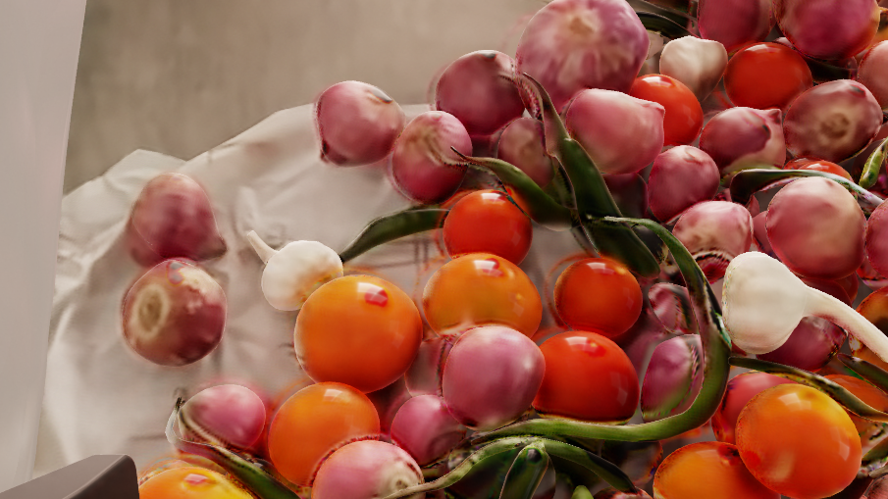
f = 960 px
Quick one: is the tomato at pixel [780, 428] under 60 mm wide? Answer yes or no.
yes

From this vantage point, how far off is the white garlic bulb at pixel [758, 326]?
351 mm

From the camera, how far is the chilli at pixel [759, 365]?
368 mm

